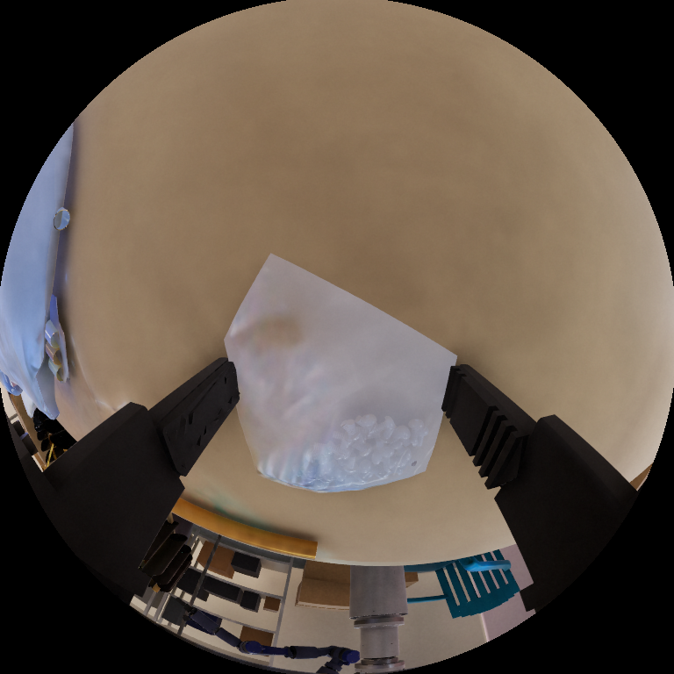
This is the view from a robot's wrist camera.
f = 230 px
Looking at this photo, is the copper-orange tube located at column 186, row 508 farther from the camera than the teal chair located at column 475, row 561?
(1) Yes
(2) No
2
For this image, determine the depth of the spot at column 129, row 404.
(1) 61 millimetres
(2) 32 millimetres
2
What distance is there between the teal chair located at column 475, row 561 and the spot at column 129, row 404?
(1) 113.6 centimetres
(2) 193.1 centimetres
1
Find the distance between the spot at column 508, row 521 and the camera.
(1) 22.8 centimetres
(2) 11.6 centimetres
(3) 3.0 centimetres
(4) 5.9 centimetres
3
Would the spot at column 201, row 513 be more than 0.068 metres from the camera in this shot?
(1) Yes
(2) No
1
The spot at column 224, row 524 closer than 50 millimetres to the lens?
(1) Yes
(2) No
2
